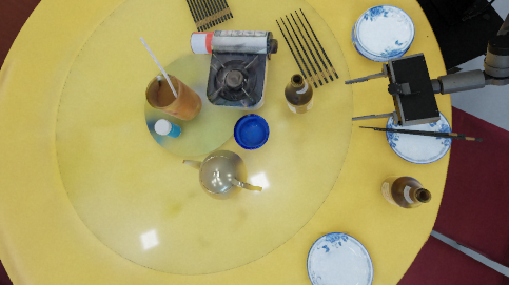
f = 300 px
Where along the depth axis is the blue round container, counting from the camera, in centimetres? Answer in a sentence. The depth is 87.7 centimeters.
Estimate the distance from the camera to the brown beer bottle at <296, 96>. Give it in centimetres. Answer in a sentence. The brown beer bottle at <296, 96> sits about 72.2 centimeters away.
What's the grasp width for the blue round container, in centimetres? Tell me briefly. About 10.2 centimeters, judging by the image.
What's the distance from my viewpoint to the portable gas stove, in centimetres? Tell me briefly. 87.3 centimeters.
